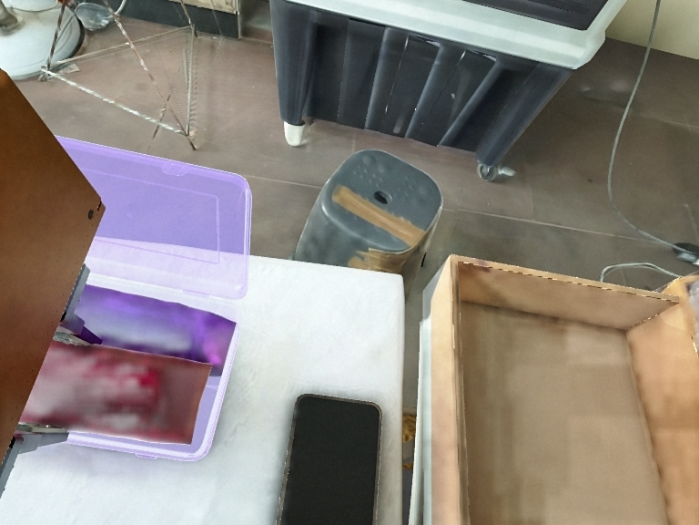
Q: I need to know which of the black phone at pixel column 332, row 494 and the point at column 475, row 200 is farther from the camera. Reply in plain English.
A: It's the point at column 475, row 200.
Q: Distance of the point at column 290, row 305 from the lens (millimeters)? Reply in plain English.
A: Close to 384 millimetres.
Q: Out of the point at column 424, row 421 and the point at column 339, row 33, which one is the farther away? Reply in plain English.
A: The point at column 339, row 33 is more distant.
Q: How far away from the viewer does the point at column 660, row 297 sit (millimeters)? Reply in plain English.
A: 376 millimetres, roughly.
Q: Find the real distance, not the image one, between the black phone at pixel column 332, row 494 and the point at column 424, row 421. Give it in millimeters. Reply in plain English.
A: I'd say 98 millimetres.
